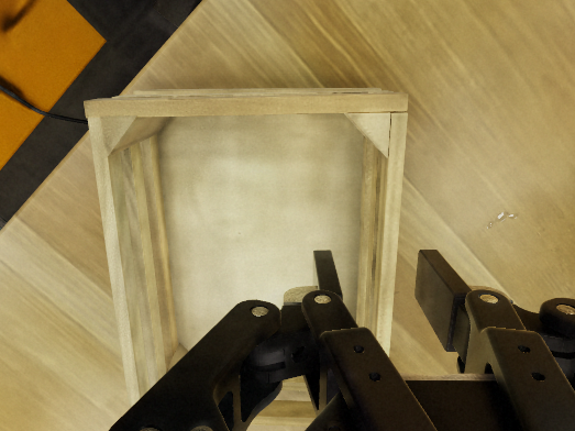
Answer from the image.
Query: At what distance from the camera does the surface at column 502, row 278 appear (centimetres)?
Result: 21.9 cm
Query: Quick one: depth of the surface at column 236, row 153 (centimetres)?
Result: 19.9 cm
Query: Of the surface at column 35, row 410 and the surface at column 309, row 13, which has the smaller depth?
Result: the surface at column 309, row 13
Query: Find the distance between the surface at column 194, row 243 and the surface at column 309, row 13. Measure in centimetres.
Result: 12.3 cm
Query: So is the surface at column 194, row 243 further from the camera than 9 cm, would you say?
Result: yep
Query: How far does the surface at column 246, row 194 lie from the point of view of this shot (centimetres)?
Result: 20.5 cm
